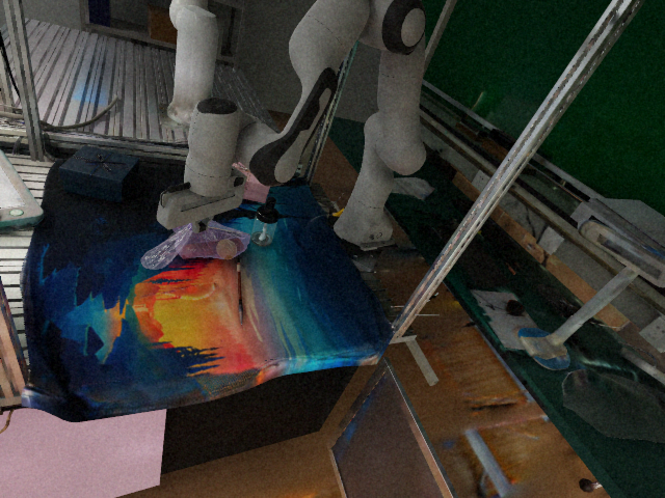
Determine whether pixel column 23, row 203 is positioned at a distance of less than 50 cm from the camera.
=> no
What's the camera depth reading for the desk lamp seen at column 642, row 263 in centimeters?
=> 89.6 cm
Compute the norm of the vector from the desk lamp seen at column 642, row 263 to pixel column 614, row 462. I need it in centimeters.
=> 48.8 cm
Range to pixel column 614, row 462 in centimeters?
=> 86.3 cm
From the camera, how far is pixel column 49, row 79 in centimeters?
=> 131.7 cm
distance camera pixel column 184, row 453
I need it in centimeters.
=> 107.0 cm
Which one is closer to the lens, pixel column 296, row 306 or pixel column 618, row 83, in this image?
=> pixel column 296, row 306
